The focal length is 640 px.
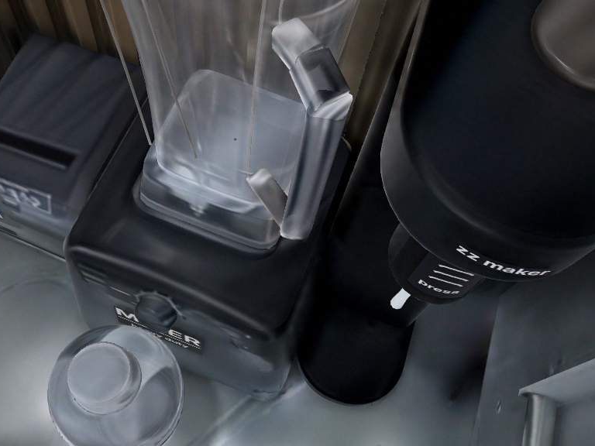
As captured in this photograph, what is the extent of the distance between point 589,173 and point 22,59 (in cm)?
48.8

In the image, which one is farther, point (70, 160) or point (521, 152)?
point (70, 160)

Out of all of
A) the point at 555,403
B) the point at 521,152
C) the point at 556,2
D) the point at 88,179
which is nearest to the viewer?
the point at 521,152

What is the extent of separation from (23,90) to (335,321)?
13.51 inches

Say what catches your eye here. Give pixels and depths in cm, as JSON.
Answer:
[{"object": "translucent shaker", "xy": [161, 440], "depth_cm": 44.1}]

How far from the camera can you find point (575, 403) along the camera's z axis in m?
0.374

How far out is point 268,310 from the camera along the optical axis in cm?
44.5

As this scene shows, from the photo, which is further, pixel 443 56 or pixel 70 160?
pixel 70 160

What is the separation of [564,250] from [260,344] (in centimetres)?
26.2

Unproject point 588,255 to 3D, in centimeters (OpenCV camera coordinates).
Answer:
(19.5, 2.2, 42.6)

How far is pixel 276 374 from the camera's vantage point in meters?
0.517

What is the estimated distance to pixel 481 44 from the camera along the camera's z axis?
0.845 feet

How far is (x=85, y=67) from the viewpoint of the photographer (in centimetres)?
55.9

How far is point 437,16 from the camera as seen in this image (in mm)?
261

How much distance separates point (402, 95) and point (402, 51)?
74 mm

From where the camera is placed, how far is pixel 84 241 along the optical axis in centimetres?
45.2

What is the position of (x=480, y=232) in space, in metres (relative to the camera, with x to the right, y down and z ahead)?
(0.067, 0.004, 0.231)

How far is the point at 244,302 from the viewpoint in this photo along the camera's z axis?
17.55 inches
